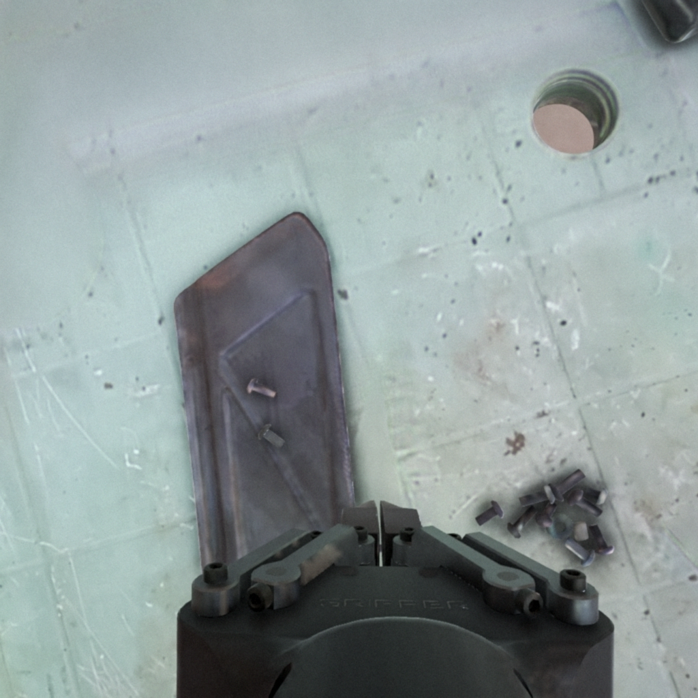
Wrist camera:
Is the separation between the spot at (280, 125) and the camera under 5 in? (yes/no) no
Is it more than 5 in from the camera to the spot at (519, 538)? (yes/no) yes
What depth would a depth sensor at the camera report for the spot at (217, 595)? 4.3 in
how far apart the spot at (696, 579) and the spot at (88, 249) 13.9 in
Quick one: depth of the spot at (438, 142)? 10.9 in
